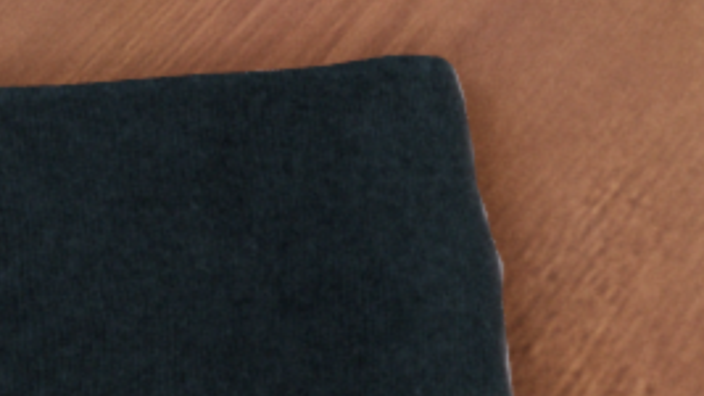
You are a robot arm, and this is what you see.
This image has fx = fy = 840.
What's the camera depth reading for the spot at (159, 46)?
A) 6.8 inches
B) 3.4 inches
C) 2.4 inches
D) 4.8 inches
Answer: A)
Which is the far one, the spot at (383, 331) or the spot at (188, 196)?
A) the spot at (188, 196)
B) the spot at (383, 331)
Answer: A)
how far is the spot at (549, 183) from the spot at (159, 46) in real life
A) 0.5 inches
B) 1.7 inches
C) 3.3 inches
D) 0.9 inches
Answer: C)
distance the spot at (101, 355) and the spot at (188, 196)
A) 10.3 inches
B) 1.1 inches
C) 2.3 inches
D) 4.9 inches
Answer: B)
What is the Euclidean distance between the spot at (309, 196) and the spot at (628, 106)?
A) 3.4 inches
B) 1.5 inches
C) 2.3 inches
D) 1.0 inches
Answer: C)
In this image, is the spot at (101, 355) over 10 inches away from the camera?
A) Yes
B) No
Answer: B)
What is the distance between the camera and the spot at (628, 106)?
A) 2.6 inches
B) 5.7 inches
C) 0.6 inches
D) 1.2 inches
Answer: B)
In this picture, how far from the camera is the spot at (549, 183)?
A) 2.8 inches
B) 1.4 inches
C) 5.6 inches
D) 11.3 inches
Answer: C)
